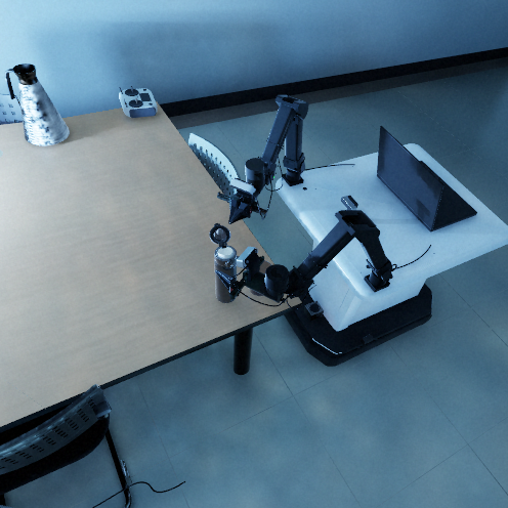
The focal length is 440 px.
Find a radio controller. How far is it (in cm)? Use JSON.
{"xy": [139, 100], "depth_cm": 198.3}
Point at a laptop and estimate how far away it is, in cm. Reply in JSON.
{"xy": [430, 187], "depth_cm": 161.6}
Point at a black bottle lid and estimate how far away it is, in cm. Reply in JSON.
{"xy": [227, 253], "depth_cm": 127.3}
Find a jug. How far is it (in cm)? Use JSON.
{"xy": [36, 111], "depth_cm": 169.1}
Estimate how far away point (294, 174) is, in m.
1.806
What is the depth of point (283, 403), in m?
2.039
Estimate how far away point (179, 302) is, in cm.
140.1
